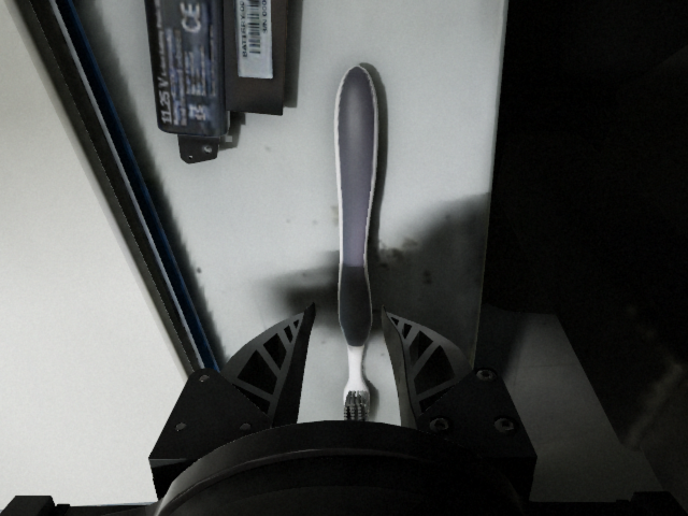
ok so the black laptop battery near <192, 38> and the spot at pixel <197, 215>, which one is further away from the camera in this shot
spot at pixel <197, 215>
Using depth, how far is the black laptop battery near <192, 38> from the spot at pixel <197, 215>? Answer in cm. Leave out the unit.
7.6
What's the distance between the spot at pixel <507, 241> and the spot at pixel <487, 323>? Answer in cm. Leave out the unit.
29.0
Give an estimate of the distance between the spot at pixel <320, 313> and the spot at pixel <166, 76>. Answer in cm. Leave out the unit.
12.4
How far from the spot at pixel <45, 345> is the spot at pixel <97, 116>? Answer in cm. Leave out the unit.
10.1
Guess how far the spot at pixel <507, 241> is from the lens. Answer in cm. Leave out the unit.
95.3
Which is further into the scene, the spot at pixel <487, 323> or the spot at pixel <166, 76>?
spot at pixel <487, 323>
